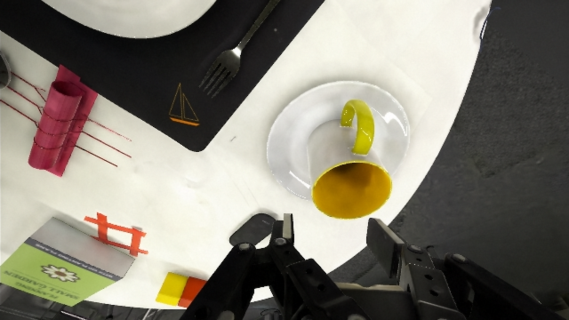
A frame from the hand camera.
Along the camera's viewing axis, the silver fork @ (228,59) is 23.9 cm out.
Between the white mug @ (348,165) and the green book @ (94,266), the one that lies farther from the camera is the green book.
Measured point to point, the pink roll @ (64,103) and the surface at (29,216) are 33.9 cm apart.
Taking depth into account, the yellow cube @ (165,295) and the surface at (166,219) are 21.2 cm apart.
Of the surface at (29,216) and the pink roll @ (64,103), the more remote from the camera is the surface at (29,216).
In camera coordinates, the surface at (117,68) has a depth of 25.1 cm.
